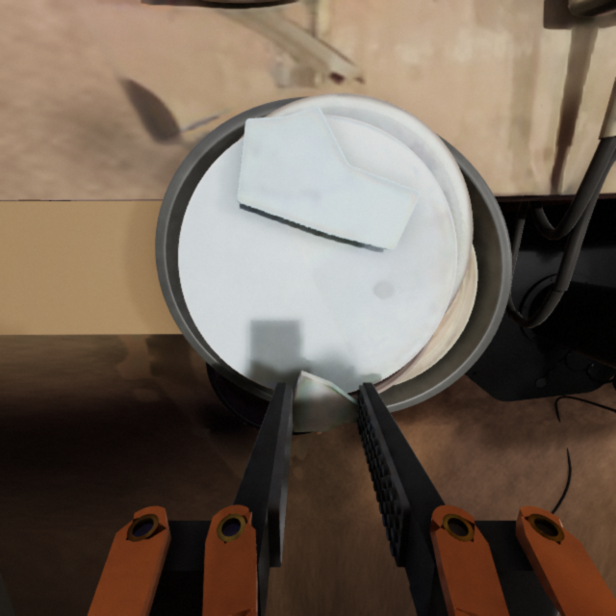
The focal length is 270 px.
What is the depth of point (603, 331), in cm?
51.7
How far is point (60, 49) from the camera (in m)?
0.167
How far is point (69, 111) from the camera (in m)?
0.175
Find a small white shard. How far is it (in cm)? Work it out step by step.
Position in the image: (317, 407)
Opposite edges: (292, 401), (355, 401)
Size in the image = 355 − 292 = 63 px
Physical size ≈ 3.0 cm
Distance = focal length × physical size ÷ size in the image = 270 × 3.0 ÷ 63 = 12.9 cm
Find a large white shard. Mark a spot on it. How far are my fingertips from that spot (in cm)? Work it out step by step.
Where the fingertips would meet: at (324, 405), depth ≈ 13.1 cm
Large white shard: at (311, 171), depth ≈ 12.1 cm
Forward = object depth − fingertip depth = 12.1 − 13.1 = -1.0 cm
Right of the fingertips ≈ -0.6 cm
Down from the fingertips ≈ -10.7 cm
Distance = √(forward² + right² + down²) = √((-1.0)² + (-0.6)² + (-10.7)²) = 10.8 cm
